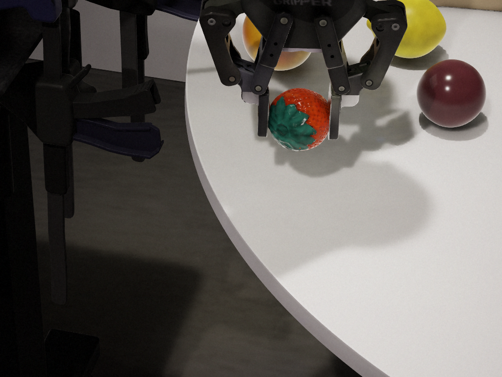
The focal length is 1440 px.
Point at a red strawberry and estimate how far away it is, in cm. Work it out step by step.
Pixel: (309, 114)
Opposite edges: (298, 87), (298, 150)
Span in the image = 150 - 87 = 63 px
Real span ≈ 4.4 cm
Distance from the camera = focal length · real span / span in the image = 1440 · 4.4 / 63 = 100.6 cm
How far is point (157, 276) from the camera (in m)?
2.11
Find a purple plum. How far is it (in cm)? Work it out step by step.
Pixel: (442, 102)
Opposite edges: (427, 69), (475, 117)
Span in the image = √((475 - 427)² + (117 - 69)²) = 68 px
Real span ≈ 5.2 cm
Distance from the camera = focal length · real span / span in the image = 1440 · 5.2 / 68 = 110.1 cm
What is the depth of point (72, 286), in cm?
208.6
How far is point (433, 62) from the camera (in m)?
1.19
